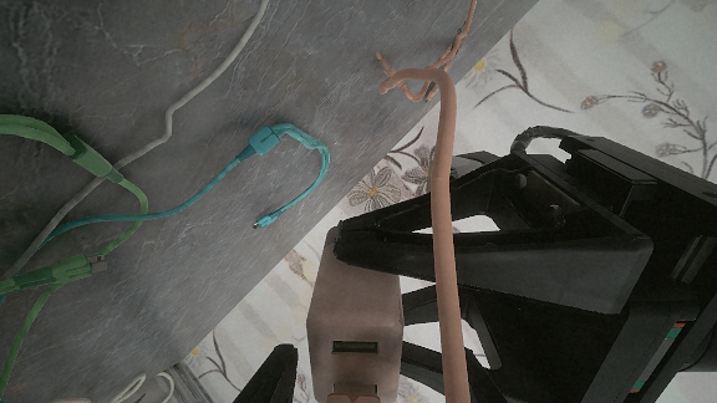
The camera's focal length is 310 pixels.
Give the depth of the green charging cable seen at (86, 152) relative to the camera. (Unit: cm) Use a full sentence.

Seen from the camera, the green charging cable seen at (86, 152) lies at a depth of 14.3 cm.

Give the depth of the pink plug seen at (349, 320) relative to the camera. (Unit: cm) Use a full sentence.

Seen from the camera, the pink plug seen at (349, 320) lies at a depth of 8.1 cm.

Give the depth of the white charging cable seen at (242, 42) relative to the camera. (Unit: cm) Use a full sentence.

Seen from the camera, the white charging cable seen at (242, 42) lies at a depth of 16.7 cm.

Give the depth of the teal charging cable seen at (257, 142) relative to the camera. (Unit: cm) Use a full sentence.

Seen from the camera, the teal charging cable seen at (257, 142) lies at a depth of 22.8 cm.

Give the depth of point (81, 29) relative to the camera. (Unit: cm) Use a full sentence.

Seen from the camera, point (81, 29) lies at a depth of 12.0 cm.

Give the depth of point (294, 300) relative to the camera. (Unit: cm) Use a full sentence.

Seen from the camera, point (294, 300) lies at a depth of 65.9 cm.

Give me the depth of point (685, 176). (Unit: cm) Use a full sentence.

Relative to the camera, point (685, 176) sits at a depth of 8.3 cm.

